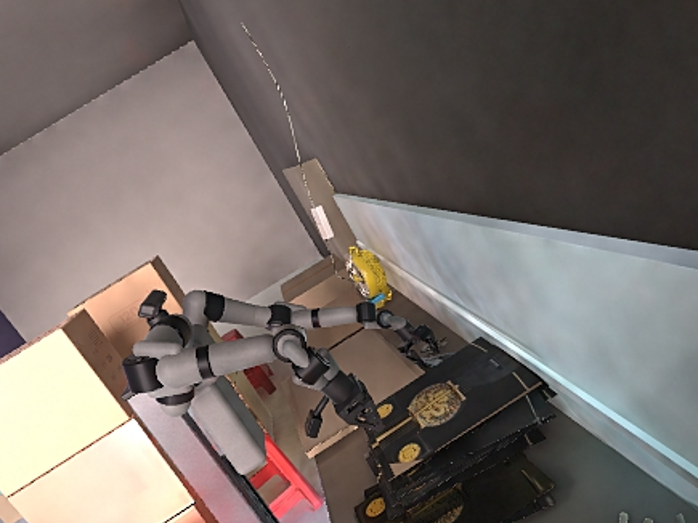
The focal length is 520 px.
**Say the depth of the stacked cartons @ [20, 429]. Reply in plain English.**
In camera coordinates, the stacked cartons @ [20, 429] has a depth of 1.99m.

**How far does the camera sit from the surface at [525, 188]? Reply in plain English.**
The surface at [525, 188] lies at roughly 0.83m from the camera.

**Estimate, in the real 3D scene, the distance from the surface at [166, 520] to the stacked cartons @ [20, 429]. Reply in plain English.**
The distance from the surface at [166, 520] to the stacked cartons @ [20, 429] is 0.72m.

